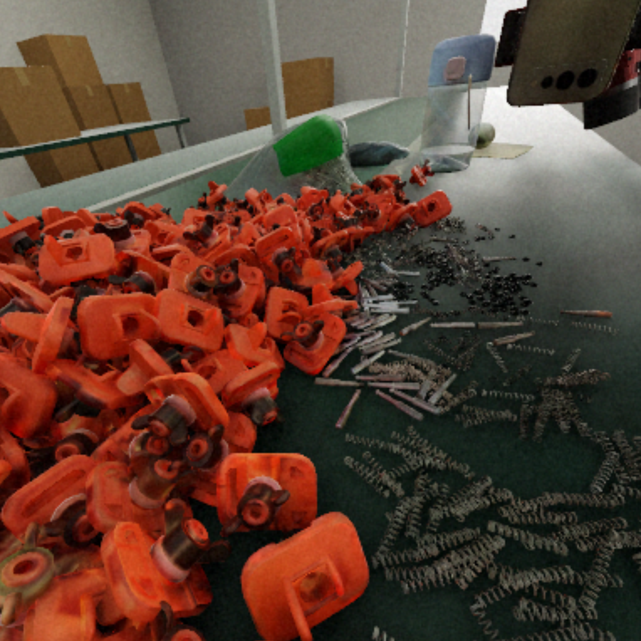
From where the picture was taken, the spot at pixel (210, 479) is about 11.7 centimetres away.
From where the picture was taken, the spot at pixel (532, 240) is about 30.3 centimetres away.
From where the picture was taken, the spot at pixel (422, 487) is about 11.6 centimetres away.
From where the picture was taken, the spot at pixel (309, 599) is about 8.3 centimetres away.
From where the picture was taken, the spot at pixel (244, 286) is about 18.9 centimetres away.
